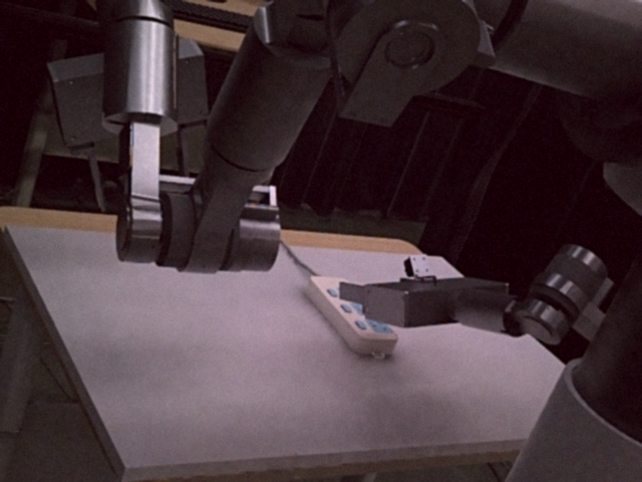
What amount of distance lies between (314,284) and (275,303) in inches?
2.85

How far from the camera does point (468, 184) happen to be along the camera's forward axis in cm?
261.8

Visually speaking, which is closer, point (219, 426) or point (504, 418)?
point (219, 426)

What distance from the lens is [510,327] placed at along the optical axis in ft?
3.63

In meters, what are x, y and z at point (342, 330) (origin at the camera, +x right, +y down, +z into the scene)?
(0.030, 0.124, 1.352)

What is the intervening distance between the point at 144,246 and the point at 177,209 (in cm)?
4.5

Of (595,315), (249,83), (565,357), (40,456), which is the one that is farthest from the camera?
(565,357)

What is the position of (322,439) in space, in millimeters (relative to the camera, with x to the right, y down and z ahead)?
(2, 226, 1115)

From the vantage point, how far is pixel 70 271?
125.8 centimetres

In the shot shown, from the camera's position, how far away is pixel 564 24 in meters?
0.61

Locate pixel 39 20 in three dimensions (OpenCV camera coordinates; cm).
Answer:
(-53.6, -42.0, 186.1)

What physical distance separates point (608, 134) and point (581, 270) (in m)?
0.39

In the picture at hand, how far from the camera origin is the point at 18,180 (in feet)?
8.48

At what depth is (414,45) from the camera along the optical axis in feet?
1.84

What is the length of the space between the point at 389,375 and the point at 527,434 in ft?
0.65

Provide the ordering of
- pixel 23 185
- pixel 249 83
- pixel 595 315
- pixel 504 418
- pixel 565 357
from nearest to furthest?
1. pixel 249 83
2. pixel 595 315
3. pixel 504 418
4. pixel 23 185
5. pixel 565 357

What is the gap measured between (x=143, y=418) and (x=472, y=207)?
165.2 cm

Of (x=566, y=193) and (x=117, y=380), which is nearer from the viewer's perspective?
(x=117, y=380)

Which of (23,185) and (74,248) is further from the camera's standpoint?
(23,185)

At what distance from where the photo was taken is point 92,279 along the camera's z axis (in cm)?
125.9

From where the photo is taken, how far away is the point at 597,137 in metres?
0.71

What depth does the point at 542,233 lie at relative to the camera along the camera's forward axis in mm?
2877

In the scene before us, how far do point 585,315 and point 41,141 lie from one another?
180.5cm
